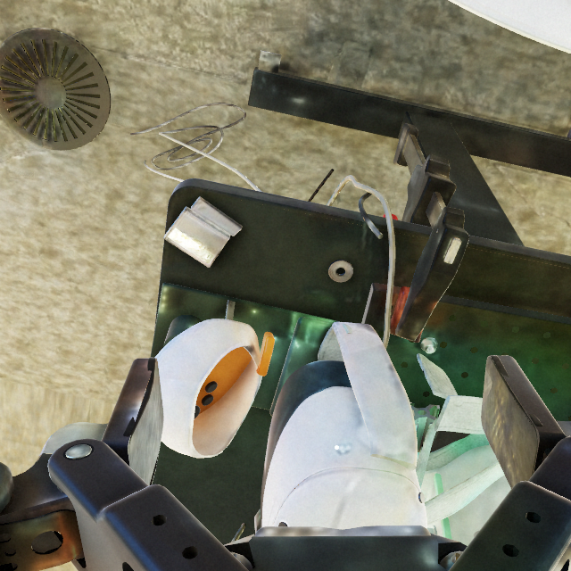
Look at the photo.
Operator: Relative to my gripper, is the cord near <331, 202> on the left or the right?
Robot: right
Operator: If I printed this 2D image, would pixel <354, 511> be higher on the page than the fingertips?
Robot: no
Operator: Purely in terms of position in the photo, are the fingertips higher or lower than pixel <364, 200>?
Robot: lower
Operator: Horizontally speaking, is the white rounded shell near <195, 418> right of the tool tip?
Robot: no
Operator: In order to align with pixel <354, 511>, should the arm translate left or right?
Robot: right
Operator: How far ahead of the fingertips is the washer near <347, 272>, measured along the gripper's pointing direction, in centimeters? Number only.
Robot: 29.4
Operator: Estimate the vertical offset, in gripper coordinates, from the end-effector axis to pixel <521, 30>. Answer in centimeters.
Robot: up by 8.2
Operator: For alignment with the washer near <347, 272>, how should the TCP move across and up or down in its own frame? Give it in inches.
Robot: right by 1.5, then down by 3.6
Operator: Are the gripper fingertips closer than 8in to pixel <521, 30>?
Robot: no
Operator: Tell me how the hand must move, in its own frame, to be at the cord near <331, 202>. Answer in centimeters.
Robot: right by 3.2, then down by 6.9, then forward by 41.3
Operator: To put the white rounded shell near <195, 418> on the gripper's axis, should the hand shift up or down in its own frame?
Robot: down
